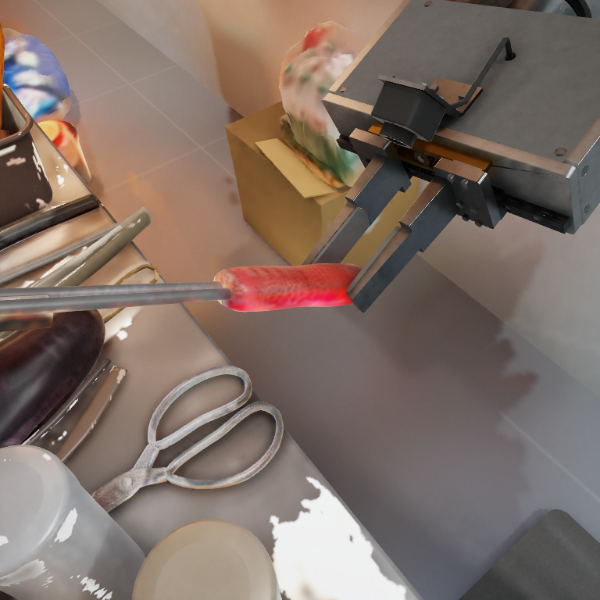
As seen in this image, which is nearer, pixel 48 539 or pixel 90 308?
pixel 90 308

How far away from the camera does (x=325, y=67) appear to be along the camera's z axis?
3.918ft

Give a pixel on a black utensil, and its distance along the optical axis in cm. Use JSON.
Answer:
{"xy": [86, 201], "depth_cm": 59.2}

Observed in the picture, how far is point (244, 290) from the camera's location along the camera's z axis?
0.227m

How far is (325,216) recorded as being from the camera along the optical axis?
128.7cm

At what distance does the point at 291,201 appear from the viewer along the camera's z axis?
138.3cm

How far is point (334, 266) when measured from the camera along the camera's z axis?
273 millimetres

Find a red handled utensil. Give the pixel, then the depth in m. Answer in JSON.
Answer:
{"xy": [38, 312], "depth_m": 0.177}

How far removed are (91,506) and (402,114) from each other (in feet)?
0.808

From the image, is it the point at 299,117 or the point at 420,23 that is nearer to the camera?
the point at 420,23

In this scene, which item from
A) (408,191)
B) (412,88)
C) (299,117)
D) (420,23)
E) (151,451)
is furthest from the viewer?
(408,191)

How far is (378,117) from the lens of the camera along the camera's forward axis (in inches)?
9.96

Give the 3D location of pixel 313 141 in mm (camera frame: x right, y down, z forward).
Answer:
(31, -363, 1258)

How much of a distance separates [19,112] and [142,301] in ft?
1.504

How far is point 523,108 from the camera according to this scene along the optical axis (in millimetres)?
249

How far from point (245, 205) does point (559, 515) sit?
1.136 m

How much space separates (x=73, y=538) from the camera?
0.852ft

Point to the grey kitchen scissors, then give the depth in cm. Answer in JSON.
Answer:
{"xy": [123, 488], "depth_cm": 39.6}

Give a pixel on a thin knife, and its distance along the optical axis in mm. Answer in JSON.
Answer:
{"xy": [80, 426], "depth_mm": 432}

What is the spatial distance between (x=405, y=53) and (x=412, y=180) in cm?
114.7

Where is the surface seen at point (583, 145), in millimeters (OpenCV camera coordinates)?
(116, -63, 226)
